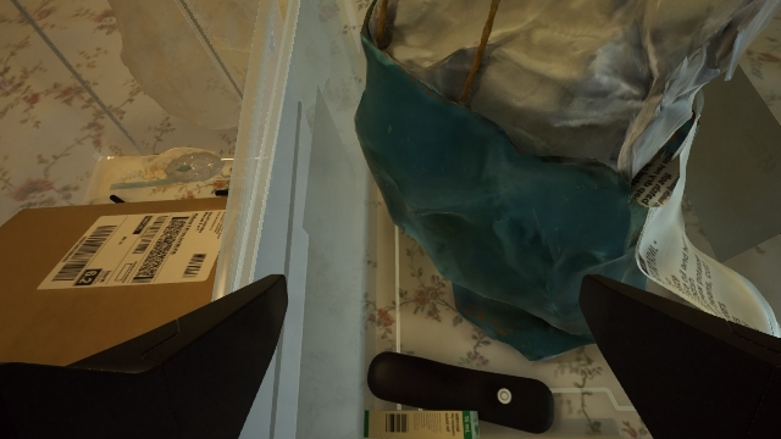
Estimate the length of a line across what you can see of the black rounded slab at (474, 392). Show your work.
True size ≈ 19.1 cm
Endpoints: (368, 369), (553, 410)
Size in the image = √((553 - 368)² + (410 - 369)²) = 189 px
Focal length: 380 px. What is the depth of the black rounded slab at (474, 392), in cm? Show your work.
Distance = focal length · true size / size in the image = 380 · 19.1 / 189 = 38.4 cm
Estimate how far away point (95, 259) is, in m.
0.361
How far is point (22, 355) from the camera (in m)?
0.286
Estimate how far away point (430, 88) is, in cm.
21.0
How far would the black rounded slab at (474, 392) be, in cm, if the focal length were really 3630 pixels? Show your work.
Distance = focal length · true size / size in the image = 3630 · 19.1 / 189 = 366.8 cm
